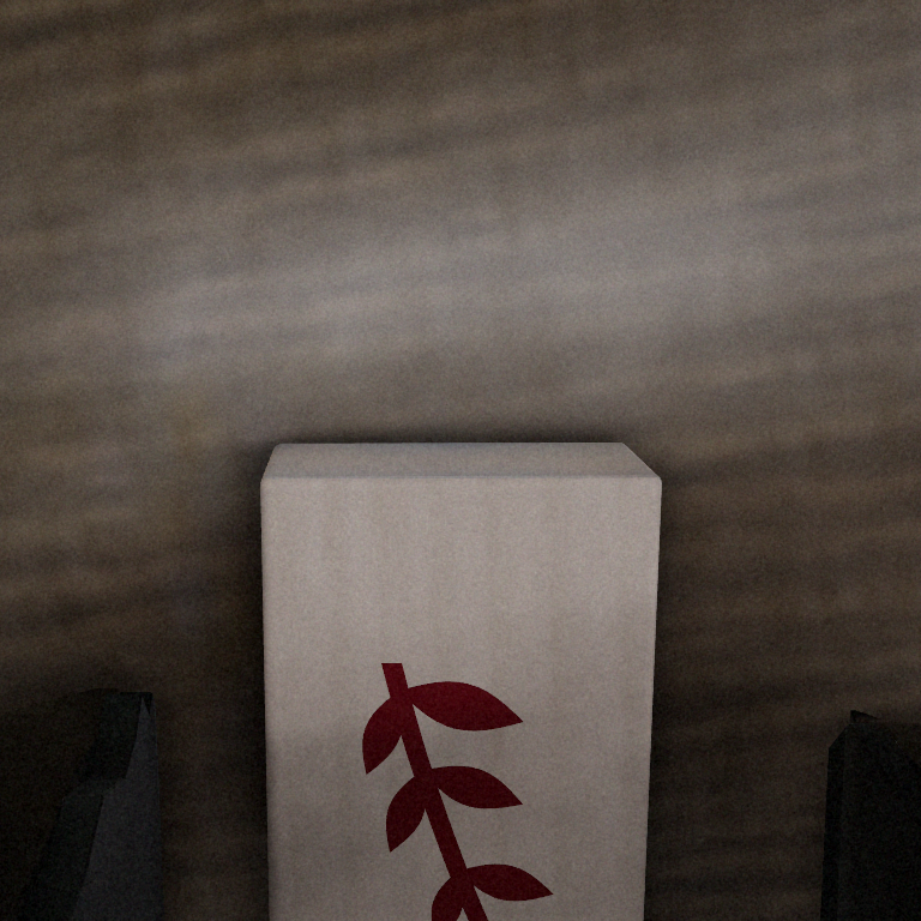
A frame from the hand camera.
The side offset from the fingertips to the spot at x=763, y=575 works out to 2.4 cm right.
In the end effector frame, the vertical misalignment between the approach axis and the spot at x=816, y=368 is 3.7 cm up.
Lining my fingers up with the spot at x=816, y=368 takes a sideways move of 2.7 cm right.
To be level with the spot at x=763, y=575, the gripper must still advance 0.9 cm.
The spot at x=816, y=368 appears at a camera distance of 10.5 cm.
